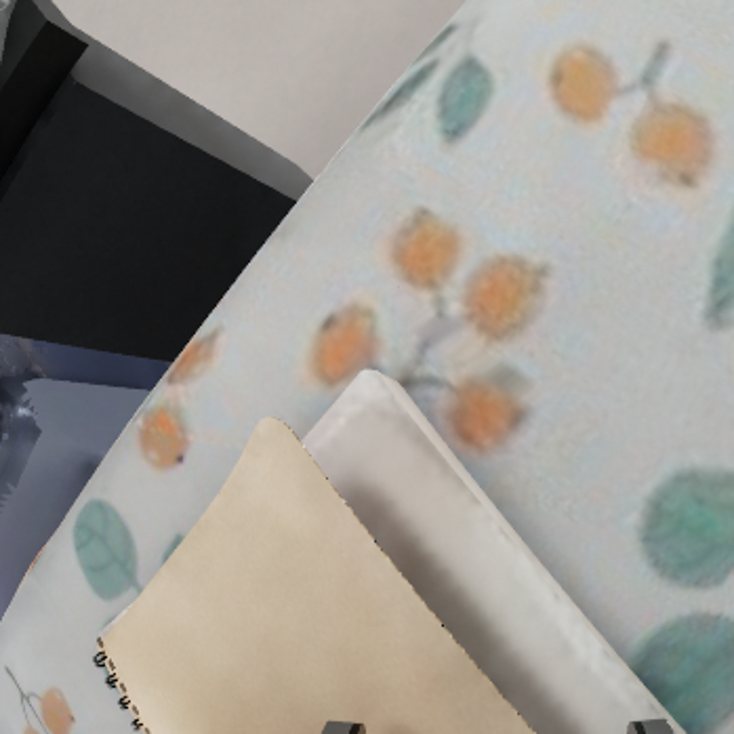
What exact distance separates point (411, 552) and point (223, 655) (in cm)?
6.1

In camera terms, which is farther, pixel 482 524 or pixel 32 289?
pixel 32 289

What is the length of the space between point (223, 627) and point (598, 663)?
0.095m

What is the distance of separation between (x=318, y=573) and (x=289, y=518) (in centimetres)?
1.3

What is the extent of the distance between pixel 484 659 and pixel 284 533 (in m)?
0.057

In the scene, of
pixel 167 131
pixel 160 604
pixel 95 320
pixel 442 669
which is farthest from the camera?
pixel 95 320

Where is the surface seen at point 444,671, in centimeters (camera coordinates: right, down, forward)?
(1.3, 6.0, 12.8)

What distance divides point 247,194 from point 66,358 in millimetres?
227

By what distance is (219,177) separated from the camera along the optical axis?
378mm

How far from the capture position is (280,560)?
15.6cm

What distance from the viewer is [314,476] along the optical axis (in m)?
0.140

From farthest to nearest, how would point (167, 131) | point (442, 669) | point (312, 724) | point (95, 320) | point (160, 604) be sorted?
point (95, 320)
point (167, 131)
point (160, 604)
point (312, 724)
point (442, 669)

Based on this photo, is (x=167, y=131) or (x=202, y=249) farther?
(x=202, y=249)

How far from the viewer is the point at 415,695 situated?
13.4 cm

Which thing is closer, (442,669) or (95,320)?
(442,669)

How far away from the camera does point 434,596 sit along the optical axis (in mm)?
164

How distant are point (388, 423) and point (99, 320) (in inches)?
11.02

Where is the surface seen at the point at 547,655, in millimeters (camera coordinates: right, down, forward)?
(40, 69, 150)

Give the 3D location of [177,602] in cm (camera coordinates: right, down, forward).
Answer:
(-5.5, 6.7, 18.7)

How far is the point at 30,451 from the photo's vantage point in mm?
453

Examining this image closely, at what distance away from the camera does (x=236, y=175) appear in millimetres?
386

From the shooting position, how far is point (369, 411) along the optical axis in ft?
0.565

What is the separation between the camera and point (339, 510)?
0.138 m
